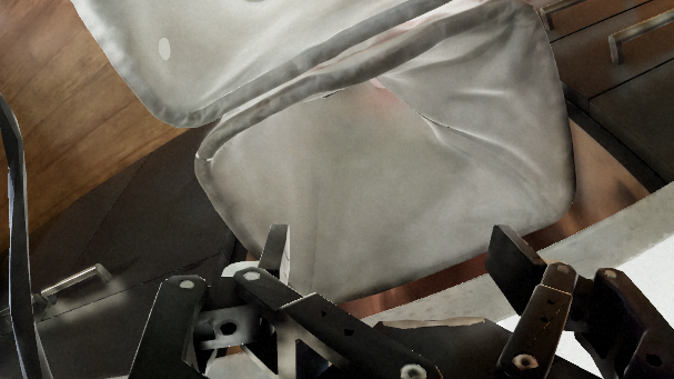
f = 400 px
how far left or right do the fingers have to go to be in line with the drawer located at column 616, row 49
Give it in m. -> right 0.288
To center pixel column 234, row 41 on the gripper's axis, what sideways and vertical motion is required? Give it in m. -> left 0.146; up 0.095
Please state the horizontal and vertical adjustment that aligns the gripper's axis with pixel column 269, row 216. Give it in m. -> left 0.088; down 0.119
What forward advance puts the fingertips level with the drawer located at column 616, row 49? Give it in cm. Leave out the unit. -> 19.4
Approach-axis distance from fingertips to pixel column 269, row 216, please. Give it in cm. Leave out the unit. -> 29.1
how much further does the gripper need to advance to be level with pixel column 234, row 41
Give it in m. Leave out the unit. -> 0.404
